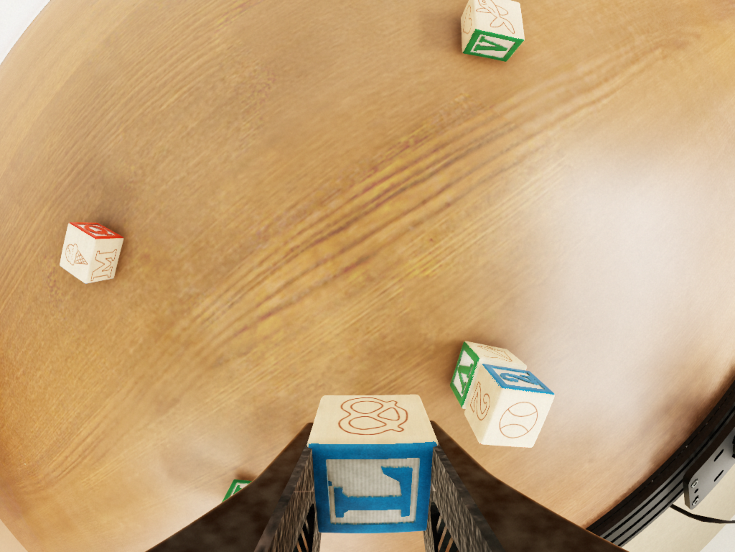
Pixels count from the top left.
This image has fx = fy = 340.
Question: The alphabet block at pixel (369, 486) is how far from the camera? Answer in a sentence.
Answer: Its depth is about 7.2 cm.

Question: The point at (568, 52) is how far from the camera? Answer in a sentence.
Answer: Its depth is about 17.4 cm.

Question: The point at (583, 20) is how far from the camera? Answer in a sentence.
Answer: Its depth is about 17.0 cm.

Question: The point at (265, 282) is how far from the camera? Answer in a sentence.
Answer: Its depth is about 19.1 cm.

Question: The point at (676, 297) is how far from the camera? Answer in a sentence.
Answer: Its depth is about 19.3 cm.

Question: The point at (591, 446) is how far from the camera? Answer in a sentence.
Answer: Its depth is about 20.6 cm.

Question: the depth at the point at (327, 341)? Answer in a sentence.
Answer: I'd say 19.5 cm.

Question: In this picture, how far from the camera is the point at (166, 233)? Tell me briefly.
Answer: Maybe 18.8 cm.

